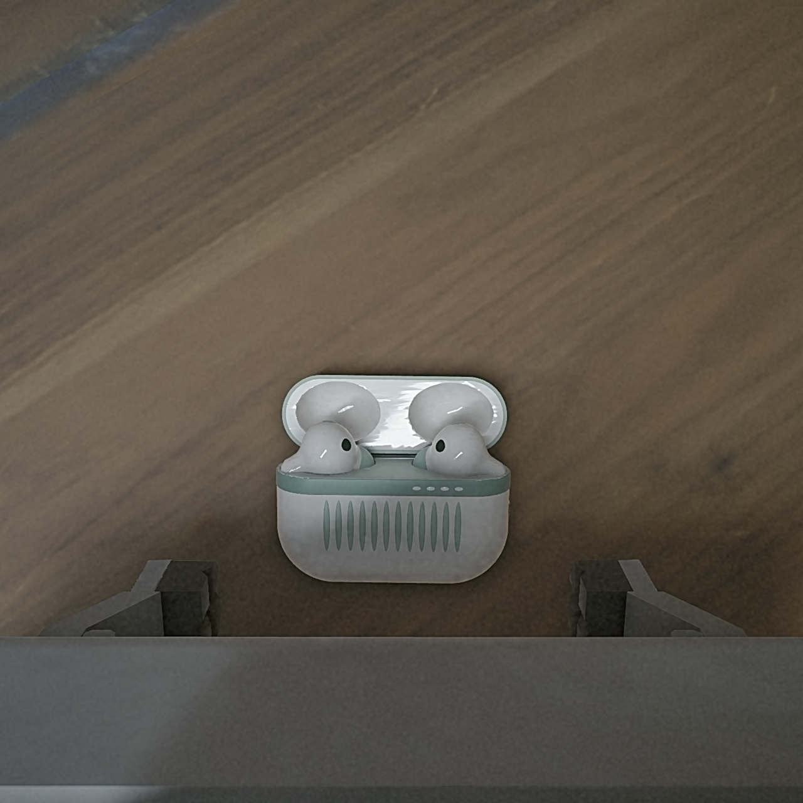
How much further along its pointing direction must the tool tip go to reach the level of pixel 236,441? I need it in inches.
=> 2.3 inches
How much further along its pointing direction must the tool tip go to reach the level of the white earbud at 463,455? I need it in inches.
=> 1.2 inches
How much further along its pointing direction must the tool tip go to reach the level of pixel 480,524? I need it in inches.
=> 1.0 inches
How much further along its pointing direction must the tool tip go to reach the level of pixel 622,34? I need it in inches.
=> 4.9 inches
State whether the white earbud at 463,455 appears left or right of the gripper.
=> Right
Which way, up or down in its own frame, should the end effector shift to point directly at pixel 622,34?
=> Up
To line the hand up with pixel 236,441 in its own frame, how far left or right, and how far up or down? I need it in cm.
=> 4.5 centimeters left and 1.4 centimeters up
